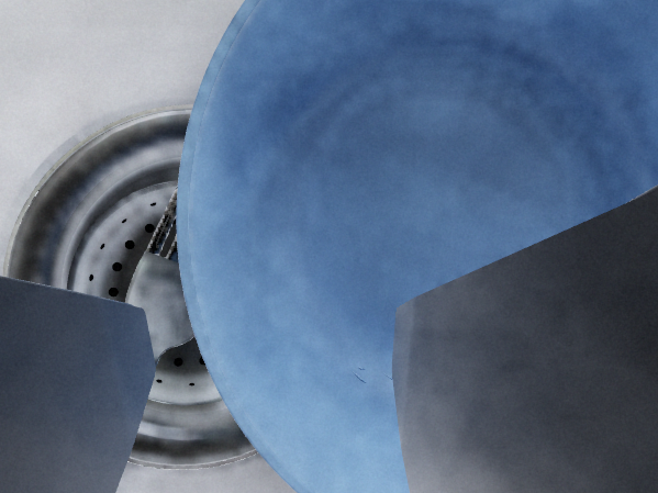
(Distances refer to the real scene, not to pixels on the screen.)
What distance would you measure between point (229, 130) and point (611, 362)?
0.490ft

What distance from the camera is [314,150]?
0.662ft

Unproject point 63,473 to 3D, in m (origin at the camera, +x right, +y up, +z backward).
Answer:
(-0.025, -0.022, -0.062)

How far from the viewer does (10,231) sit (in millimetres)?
192

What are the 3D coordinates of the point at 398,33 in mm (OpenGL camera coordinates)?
(21, 66, -200)

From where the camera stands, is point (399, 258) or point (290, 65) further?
point (399, 258)

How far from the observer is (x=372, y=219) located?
0.677 feet

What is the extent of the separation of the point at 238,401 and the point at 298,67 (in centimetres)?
9.7

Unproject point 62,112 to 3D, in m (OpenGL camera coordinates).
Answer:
(-0.080, 0.040, -0.194)

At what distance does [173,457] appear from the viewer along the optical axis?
0.660 ft

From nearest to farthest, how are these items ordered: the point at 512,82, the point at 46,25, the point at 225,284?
the point at 225,284, the point at 46,25, the point at 512,82

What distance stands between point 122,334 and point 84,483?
1.7 centimetres

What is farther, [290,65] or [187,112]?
[187,112]

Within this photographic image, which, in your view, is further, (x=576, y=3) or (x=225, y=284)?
(x=576, y=3)

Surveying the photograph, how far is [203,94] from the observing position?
0.14m

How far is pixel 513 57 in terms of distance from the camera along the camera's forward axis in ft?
0.69

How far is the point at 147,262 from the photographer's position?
21.1 centimetres

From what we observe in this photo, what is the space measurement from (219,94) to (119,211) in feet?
0.28

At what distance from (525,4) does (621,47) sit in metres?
0.03

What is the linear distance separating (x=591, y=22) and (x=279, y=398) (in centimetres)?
14.4

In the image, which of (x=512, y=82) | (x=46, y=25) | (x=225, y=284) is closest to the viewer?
(x=225, y=284)

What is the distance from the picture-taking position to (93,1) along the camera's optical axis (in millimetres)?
194

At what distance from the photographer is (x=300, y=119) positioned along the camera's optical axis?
7.77 inches
